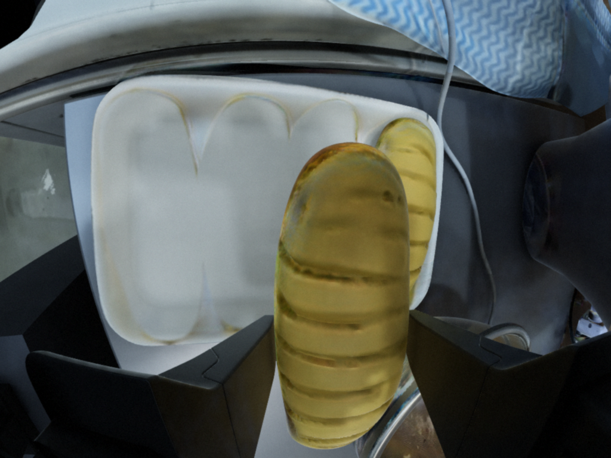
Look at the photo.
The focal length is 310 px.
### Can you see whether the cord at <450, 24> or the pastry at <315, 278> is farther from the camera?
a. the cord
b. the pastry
a

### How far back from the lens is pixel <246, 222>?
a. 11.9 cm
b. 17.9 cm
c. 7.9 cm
b

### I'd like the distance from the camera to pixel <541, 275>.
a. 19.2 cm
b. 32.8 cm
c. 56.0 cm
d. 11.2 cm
b

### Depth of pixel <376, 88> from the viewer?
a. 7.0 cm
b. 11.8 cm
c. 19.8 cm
c

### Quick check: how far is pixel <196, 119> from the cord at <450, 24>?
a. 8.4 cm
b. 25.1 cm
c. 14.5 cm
c

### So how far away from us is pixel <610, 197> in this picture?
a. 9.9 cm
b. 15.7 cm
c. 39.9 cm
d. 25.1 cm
b

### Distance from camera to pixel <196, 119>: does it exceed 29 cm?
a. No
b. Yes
a

